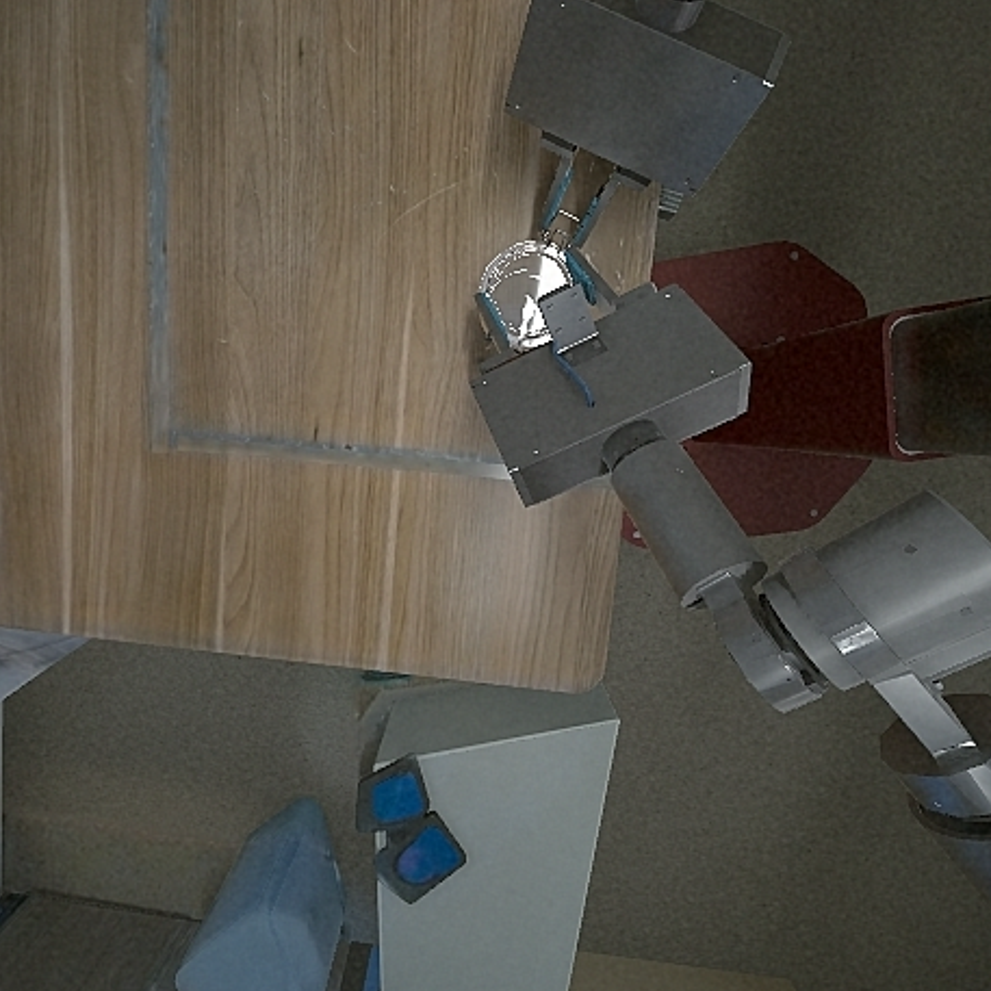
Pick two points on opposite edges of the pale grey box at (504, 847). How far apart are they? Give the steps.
Actual size ≈ 46.5 cm
Opposite edges: (375, 850), (596, 846)
Size in the image = √((596 − 375)² + (850 − 846)²) = 221 px
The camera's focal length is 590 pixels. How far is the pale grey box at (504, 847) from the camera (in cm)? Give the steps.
Depth = focal length × actual size ÷ size in the image = 590 × 46.5 ÷ 221 = 124.1 cm
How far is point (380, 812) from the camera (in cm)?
123.9
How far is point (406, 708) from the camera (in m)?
1.479
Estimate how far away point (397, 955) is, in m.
1.305
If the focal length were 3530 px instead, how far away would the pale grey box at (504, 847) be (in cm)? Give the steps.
Depth = focal length × actual size ÷ size in the image = 3530 × 46.5 ÷ 221 = 742.7 cm
